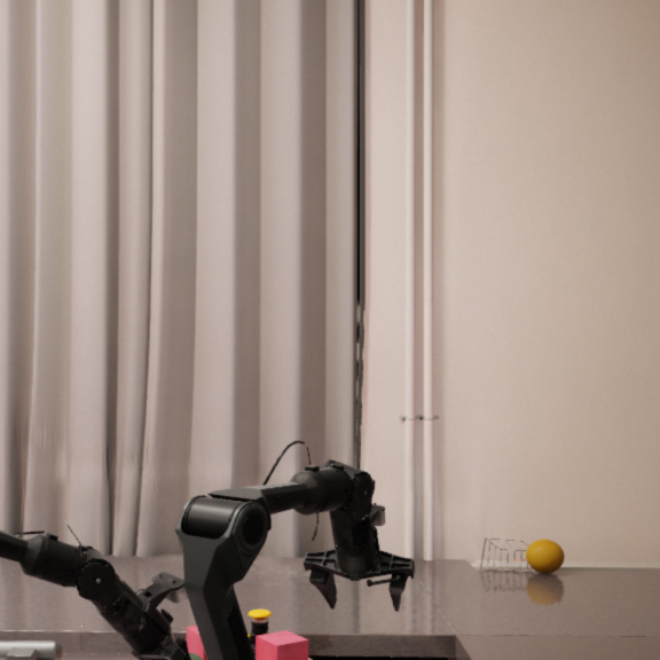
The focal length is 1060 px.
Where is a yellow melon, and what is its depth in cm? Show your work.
Location: (543, 558)
Edge pixels: (526, 556), (564, 556)
Size in pixels = 564 - 526 = 38 px
Physical size ≈ 8.2 cm
Depth = focal length * physical size / size in pixels = 1060 * 8.2 / 38 = 228.7 cm
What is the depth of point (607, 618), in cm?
199.1
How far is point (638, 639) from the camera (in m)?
1.851
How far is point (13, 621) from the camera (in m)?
1.967
